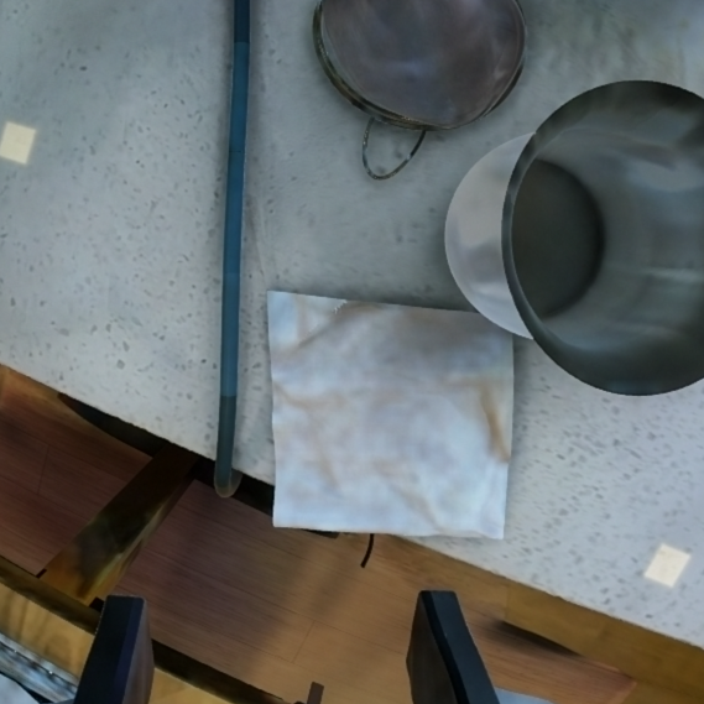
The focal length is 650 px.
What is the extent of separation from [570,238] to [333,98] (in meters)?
0.133

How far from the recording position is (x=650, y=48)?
28.8 centimetres

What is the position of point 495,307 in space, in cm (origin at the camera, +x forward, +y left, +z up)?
(22.7, -5.1, 1.6)

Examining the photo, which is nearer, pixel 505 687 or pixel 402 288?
pixel 402 288

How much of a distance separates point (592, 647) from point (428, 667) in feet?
4.845

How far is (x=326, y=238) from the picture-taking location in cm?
31.5

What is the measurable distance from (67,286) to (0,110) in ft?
0.365

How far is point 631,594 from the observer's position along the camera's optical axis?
337 millimetres

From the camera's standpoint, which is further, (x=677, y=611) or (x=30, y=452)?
(x=30, y=452)

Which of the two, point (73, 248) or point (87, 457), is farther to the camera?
point (87, 457)

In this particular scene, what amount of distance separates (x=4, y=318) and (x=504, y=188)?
284 mm

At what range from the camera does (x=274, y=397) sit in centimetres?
32.7

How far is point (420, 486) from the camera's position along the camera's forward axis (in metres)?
0.326

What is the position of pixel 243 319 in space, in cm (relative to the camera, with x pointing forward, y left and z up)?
(32.5, 5.4, 1.6)

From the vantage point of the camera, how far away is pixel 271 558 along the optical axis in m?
1.340

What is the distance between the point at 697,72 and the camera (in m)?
0.288

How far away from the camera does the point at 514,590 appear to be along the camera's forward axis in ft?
4.322
